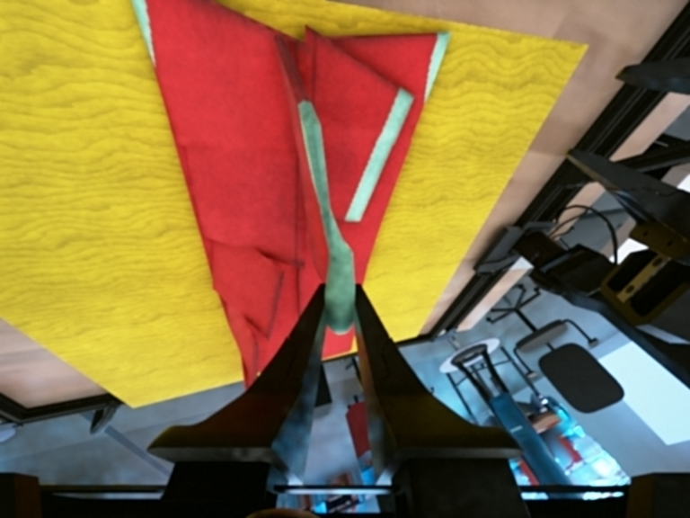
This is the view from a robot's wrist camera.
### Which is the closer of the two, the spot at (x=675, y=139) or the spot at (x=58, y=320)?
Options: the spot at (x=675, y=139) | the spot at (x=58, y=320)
the spot at (x=58, y=320)

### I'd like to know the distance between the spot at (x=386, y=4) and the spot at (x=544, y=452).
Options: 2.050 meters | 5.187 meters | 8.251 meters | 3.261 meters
2.050 meters

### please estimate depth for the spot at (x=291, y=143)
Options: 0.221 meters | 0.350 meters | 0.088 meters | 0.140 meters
0.140 meters

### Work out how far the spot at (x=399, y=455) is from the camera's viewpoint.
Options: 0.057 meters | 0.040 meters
0.057 meters

